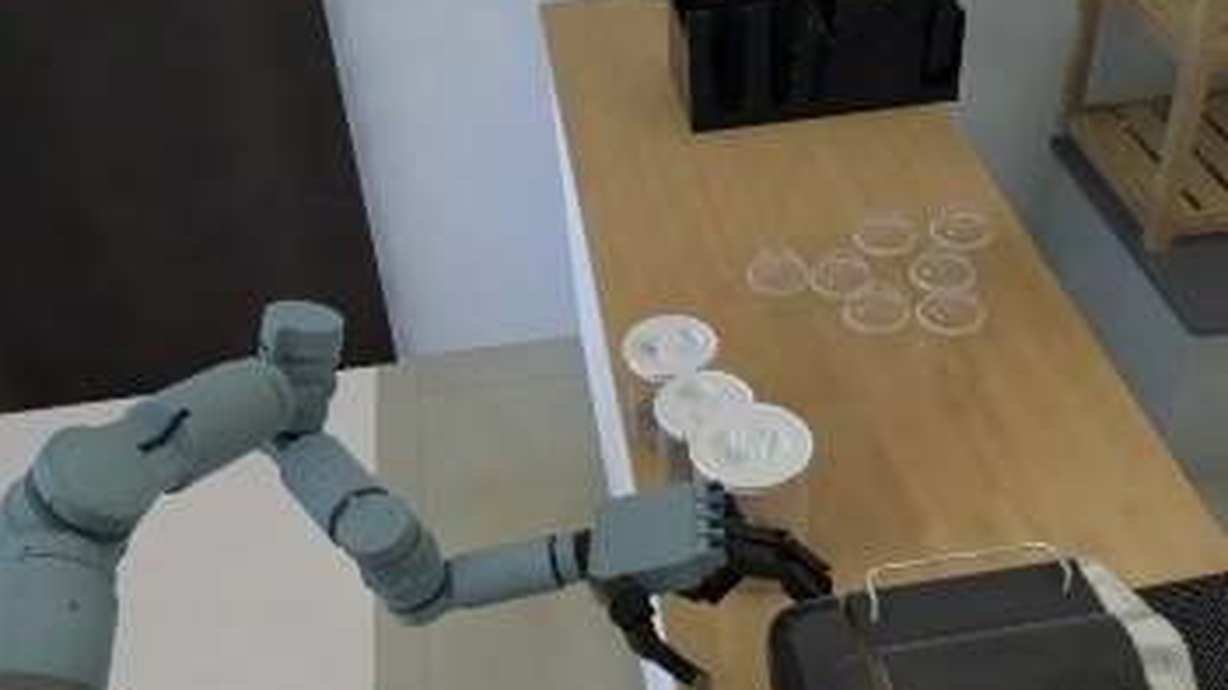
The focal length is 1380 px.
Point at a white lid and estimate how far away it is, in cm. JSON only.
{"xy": [764, 443], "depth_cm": 139.3}
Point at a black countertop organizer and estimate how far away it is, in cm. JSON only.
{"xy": [760, 26], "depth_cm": 209.8}
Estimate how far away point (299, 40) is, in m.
2.628
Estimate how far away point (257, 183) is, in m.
2.811
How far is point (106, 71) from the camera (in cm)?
263.0
